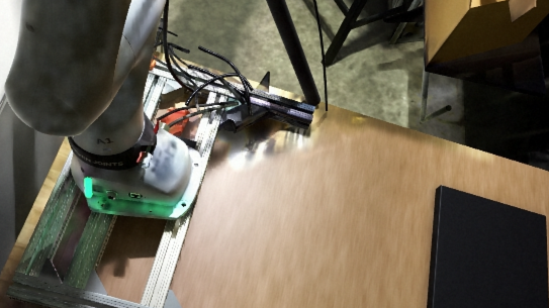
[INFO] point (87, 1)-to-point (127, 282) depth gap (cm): 39.3
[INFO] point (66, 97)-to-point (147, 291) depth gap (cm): 30.5
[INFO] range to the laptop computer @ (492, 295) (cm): 99.3
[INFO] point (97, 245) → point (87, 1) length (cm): 49.1
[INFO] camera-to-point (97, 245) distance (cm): 86.8
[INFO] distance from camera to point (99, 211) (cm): 87.3
